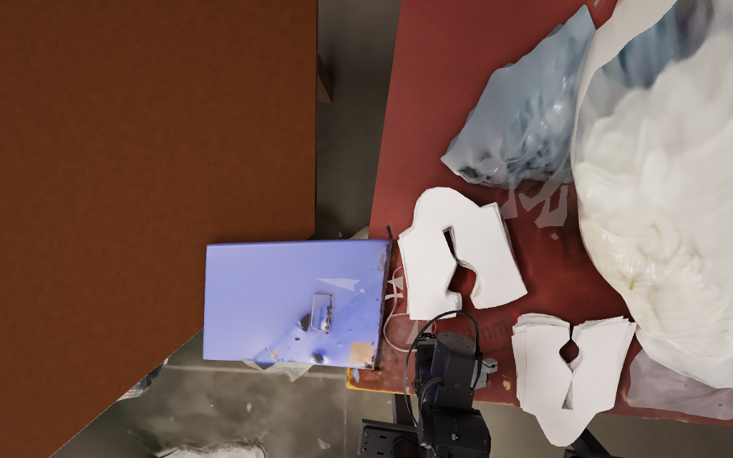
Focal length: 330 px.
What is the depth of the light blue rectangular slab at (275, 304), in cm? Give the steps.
True size ≈ 38.3 cm
Edges: (204, 304), (384, 304)
Apparent size = 384 − 204 = 180 px
Distance from the camera = focal length × true size / apparent size = 330 × 38.3 / 180 = 70.2 cm
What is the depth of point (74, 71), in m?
0.68
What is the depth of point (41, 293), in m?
0.74
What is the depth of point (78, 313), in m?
0.74
